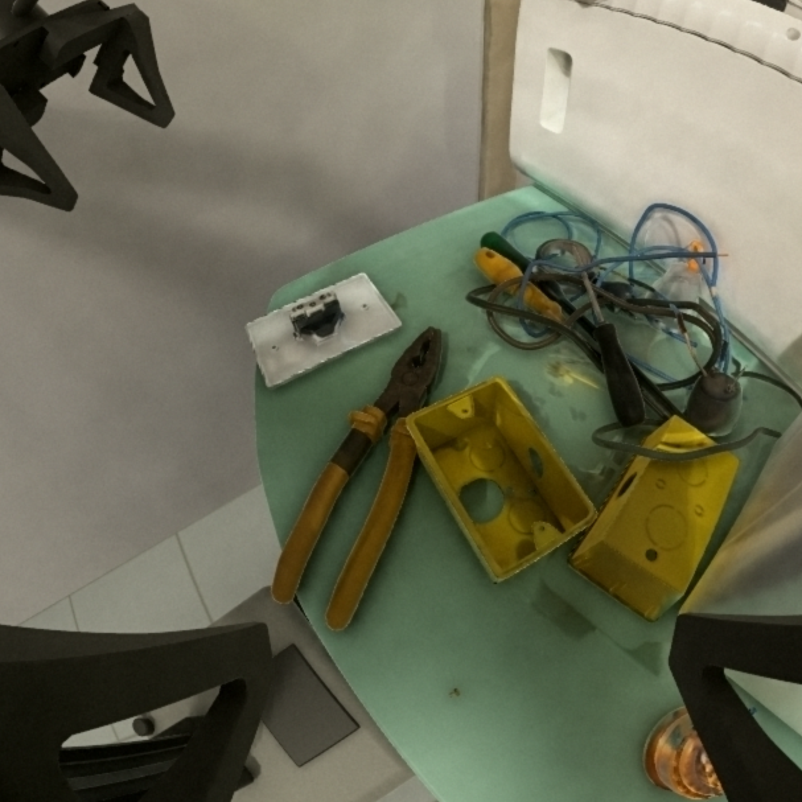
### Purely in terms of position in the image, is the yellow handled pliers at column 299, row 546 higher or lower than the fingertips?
higher

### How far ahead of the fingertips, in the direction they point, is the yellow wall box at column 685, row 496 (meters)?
0.141 m

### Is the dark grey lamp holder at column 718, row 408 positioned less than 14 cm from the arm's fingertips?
no

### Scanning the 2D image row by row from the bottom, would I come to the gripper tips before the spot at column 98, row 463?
yes

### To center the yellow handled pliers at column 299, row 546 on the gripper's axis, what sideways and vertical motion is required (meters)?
left by 0.092 m, down by 0.033 m

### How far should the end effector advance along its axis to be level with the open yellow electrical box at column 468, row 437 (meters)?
0.213 m

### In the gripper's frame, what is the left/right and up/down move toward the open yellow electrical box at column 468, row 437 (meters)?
right by 0.008 m, up by 0.027 m

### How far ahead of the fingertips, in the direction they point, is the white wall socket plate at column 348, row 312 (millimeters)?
279 mm

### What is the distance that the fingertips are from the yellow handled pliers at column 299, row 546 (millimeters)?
184 mm

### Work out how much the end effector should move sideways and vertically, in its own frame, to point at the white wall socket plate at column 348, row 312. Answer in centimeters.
left by 8.9 cm, up by 12.5 cm

